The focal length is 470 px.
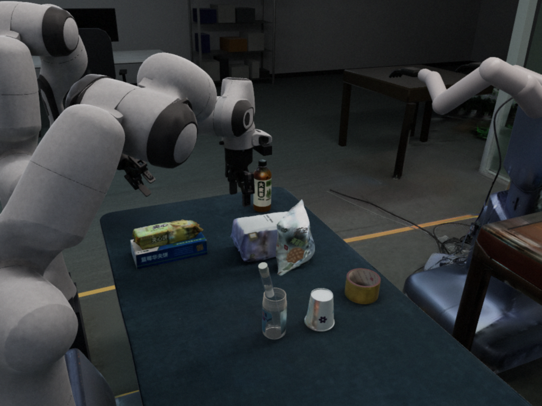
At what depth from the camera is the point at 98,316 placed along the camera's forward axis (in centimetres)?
230.1

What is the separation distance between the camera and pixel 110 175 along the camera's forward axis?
2.183 ft

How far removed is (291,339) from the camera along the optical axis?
1.100 metres

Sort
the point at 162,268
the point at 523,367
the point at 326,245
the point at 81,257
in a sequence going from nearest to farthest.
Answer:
the point at 162,268 → the point at 326,245 → the point at 523,367 → the point at 81,257

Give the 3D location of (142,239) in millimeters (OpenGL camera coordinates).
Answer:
(-369, -106, -1343)

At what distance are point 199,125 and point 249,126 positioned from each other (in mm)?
121

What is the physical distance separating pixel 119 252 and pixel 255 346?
0.587 metres

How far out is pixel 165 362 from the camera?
1.029 metres

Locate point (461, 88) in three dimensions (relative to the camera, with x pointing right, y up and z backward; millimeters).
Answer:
(723, 437, -1773)

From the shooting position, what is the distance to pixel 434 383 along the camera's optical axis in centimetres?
98.7

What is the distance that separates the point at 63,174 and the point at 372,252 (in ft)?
8.122

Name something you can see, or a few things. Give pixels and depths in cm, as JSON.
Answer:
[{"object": "snack bag", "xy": [299, 236], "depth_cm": 133.4}, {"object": "white paper cup", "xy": [323, 303], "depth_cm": 110.1}, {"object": "clear cup", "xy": [270, 319], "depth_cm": 106.7}, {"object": "drink bottle", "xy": [263, 176], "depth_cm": 163.6}, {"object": "yellow tape roll", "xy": [364, 281], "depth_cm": 129.2}, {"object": "yellow biscuit pack", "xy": [166, 235], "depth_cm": 137.6}]

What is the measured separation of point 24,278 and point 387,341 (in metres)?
0.804

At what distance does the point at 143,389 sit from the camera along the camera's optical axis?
959 mm

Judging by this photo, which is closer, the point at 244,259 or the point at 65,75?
the point at 65,75

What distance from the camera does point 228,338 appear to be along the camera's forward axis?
43.38 inches

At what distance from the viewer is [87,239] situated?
2.980 meters

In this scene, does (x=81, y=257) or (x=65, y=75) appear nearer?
(x=65, y=75)
